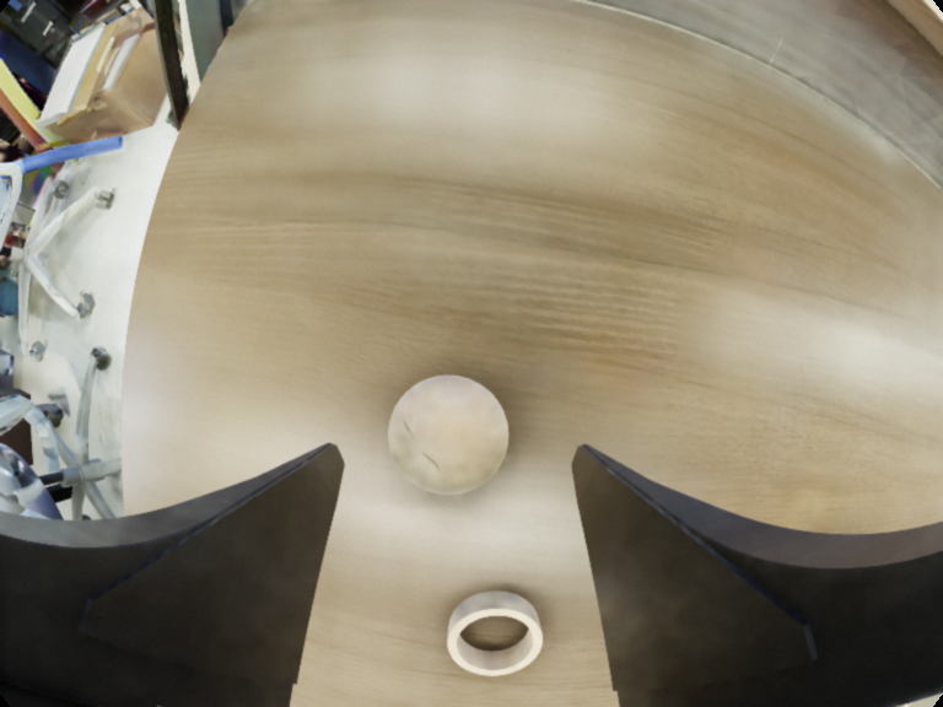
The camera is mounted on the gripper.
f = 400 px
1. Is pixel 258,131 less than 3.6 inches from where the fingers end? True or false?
False
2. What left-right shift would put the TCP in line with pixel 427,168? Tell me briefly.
Around 0.6 inches to the left.
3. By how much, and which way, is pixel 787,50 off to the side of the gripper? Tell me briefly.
Close to 8.5 inches to the right.
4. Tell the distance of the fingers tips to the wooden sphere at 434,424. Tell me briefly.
Something like 0.5 inches.
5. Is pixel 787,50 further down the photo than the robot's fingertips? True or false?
False.
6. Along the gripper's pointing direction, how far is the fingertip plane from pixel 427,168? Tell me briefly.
Pixel 427,168: 4.3 inches.
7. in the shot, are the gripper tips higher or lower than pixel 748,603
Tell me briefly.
The gripper tips are higher in the shot.
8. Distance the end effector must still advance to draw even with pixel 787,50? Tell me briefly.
7.2 inches along the approach axis.
